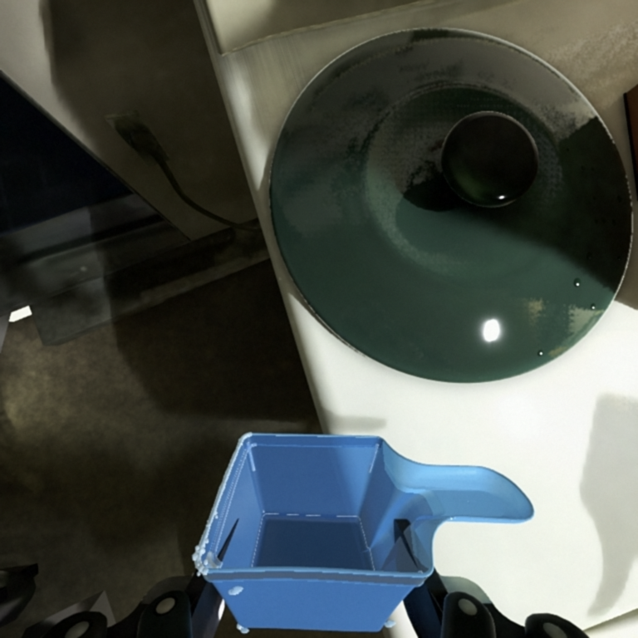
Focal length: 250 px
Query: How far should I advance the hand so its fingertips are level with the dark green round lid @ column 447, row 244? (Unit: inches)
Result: 0.6 inches
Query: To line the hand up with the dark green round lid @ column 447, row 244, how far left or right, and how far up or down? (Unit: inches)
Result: Right 3.1 inches, up 5.8 inches
